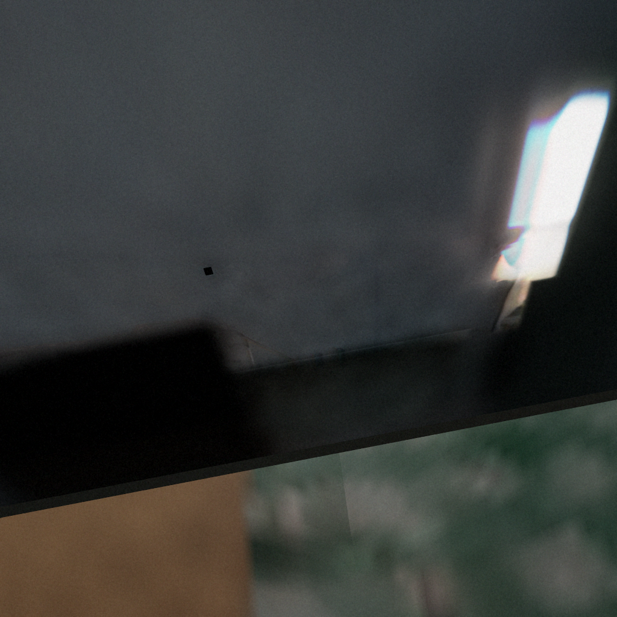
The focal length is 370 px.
[INFO] depth at the surface at (209, 269) (m): 1.27
